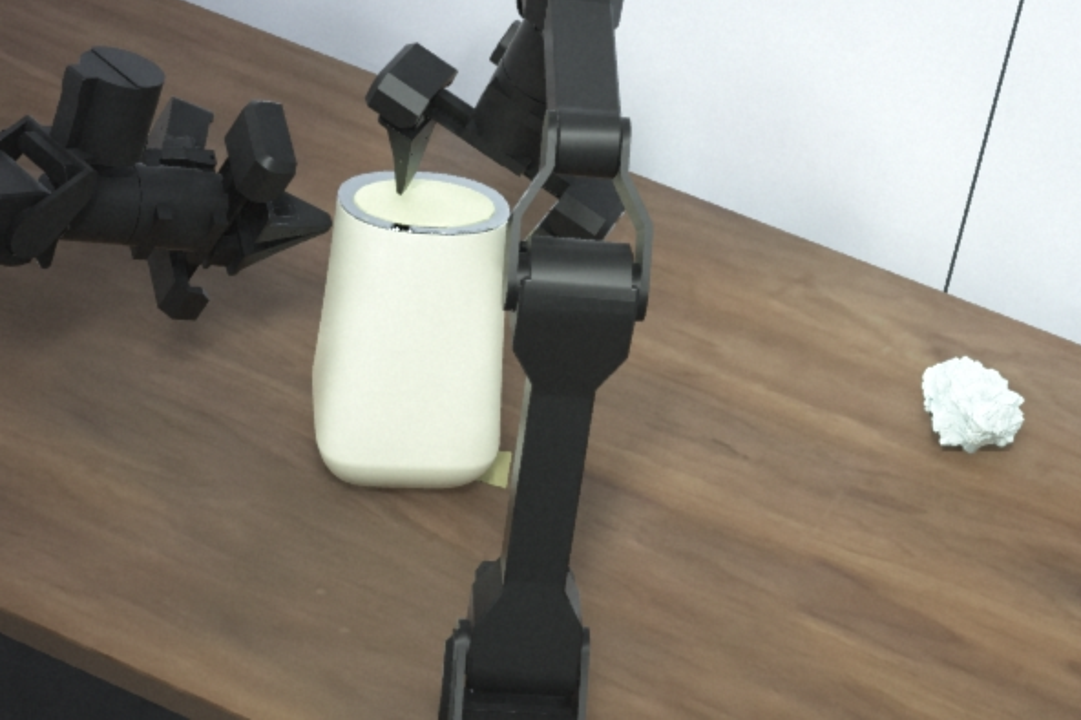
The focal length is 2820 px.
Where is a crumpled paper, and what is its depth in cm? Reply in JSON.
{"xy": [963, 410], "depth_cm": 211.9}
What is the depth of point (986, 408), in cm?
211.1
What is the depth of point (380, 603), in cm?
192.3
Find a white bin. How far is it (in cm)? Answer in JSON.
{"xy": [415, 417], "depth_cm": 196.6}
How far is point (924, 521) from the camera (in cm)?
208.7
